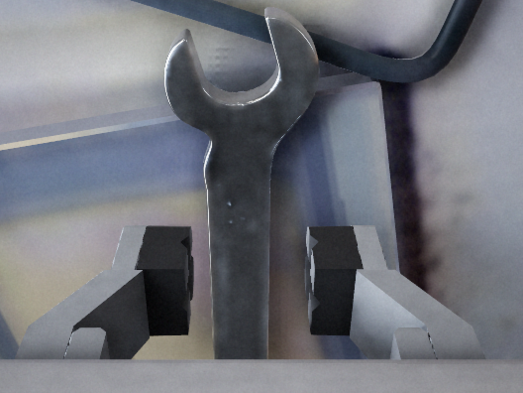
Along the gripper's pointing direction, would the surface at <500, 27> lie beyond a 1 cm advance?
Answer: Yes.
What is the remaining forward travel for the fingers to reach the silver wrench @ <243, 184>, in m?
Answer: For the fingertips to be even with the silver wrench @ <243, 184>, the arm must advance 0.015 m.
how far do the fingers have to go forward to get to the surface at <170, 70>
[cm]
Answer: Ignoring sideways offset, the surface at <170, 70> is ahead of the fingertips along the gripper's axis by 1.4 cm.
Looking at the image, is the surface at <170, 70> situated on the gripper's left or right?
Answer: Relative to the end effector, the surface at <170, 70> falls on the left.
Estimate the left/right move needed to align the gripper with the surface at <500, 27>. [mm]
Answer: The left/right gap between the gripper fingers and the surface at <500, 27> measures 59 mm to the right.
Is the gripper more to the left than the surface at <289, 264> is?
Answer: Yes.
